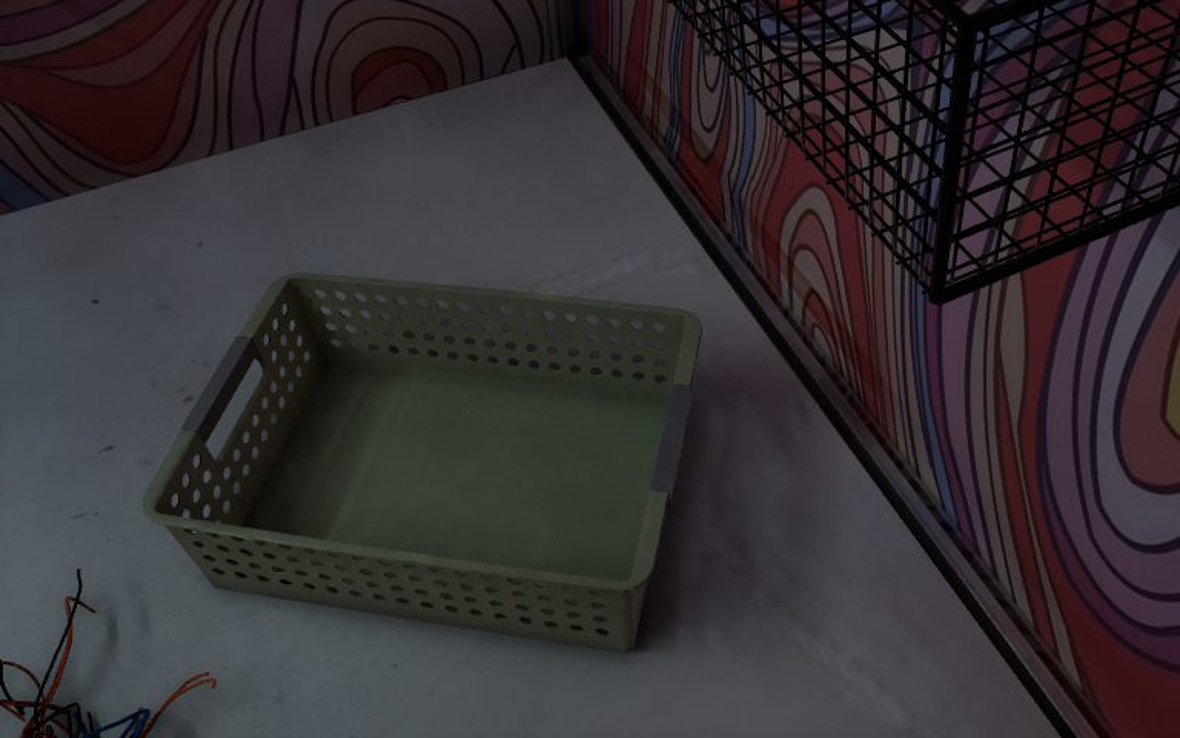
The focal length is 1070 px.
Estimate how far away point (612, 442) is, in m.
0.718
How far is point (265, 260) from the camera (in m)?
0.877
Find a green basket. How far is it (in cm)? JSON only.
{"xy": [420, 440], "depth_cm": 73.1}
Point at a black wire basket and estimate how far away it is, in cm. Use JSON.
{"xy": [961, 53], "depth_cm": 22.0}
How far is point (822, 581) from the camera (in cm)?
63.6
